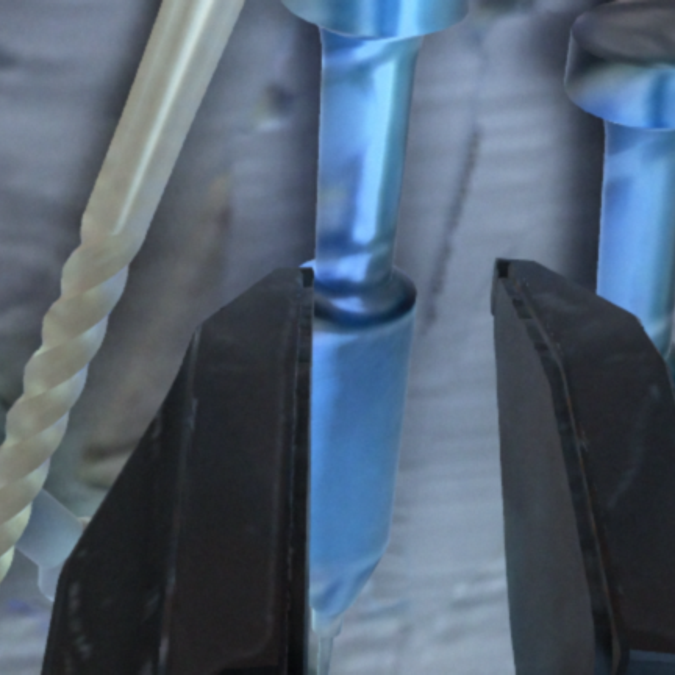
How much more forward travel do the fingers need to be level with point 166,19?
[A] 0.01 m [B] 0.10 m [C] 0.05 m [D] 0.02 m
[D] 0.02 m
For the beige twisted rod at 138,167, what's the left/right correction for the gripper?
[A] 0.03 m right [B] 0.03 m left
[B] 0.03 m left
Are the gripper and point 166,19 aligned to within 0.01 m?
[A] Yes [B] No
[B] No
